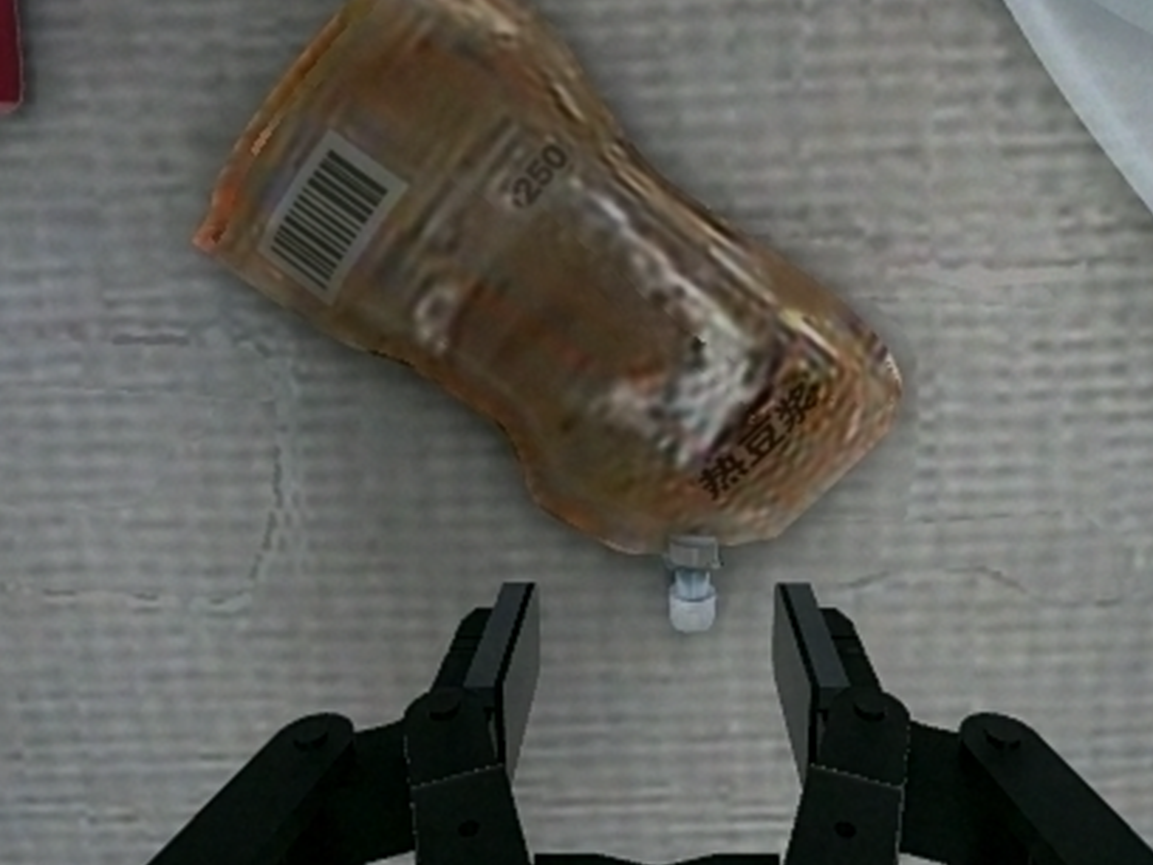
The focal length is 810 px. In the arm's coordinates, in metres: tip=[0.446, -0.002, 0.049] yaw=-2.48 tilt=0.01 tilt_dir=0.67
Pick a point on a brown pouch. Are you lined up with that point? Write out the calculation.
Brown pouch: at (560, 295)
Where the gripper would land: (658, 505)
Offset right in the image ≈ -0.025 m
Offset up in the image ≈ 0.062 m
Image right, in the arm's axes = (cos(yaw), sin(yaw)) = (cos(-2.48), sin(-2.48)) = (-0.789, -0.614)
Image up, in the arm's axes = (-sin(yaw), cos(yaw)) = (0.614, -0.789)
Move = offset right × image right + offset up × image up = -0.025 × (-0.789, -0.614) + 0.062 × (0.614, -0.789) = (0.058, -0.034) m
Goal = tip + move = (0.446, -0.002) + (0.058, -0.034) = (0.504, -0.036) m
Length of the move = √(0.058² + (-0.034)²) = 0.067 m
Lined up (within 0.02 m)? 0.067 ≥ 0.02, so no
